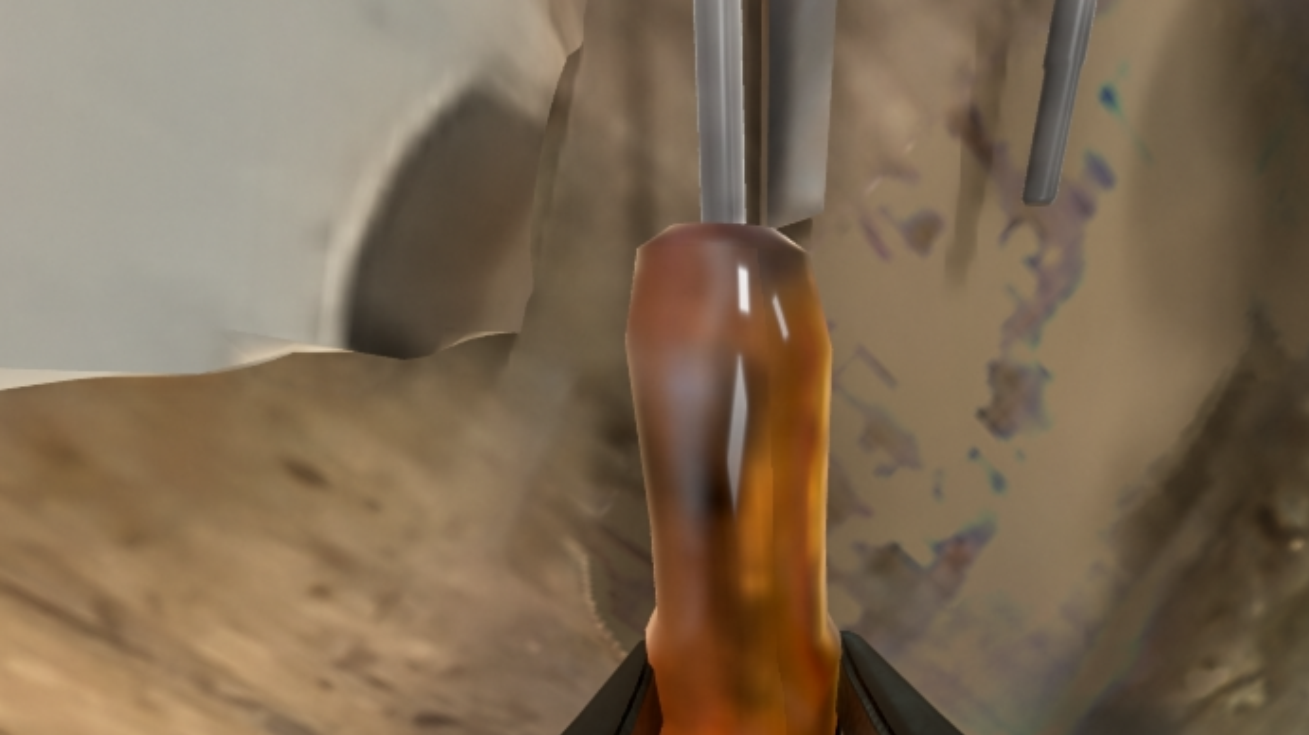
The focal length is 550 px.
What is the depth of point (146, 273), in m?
0.044
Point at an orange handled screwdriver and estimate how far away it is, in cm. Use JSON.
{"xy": [737, 535], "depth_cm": 6.9}
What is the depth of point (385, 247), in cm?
6.6
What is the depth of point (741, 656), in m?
0.073
